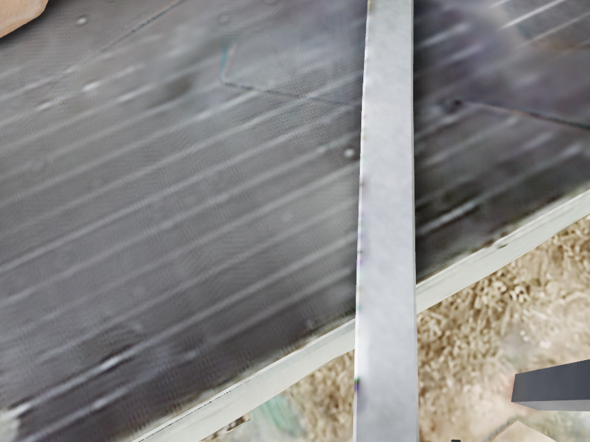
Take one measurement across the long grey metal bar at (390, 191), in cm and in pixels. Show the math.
Actual span ≈ 2.1 cm
Edge pixels: (359, 191), (414, 191)
Span in the image = 414 - 359 = 55 px
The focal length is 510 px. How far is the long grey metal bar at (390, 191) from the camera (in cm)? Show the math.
Depth = focal length · actual span / span in the image = 510 · 2.1 / 55 = 19.5 cm
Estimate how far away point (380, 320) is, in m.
0.169
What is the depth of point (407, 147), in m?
0.194
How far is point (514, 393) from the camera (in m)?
1.022
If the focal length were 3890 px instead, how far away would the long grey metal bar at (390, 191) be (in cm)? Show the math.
Depth = focal length · actual span / span in the image = 3890 · 2.1 / 55 = 148.5 cm
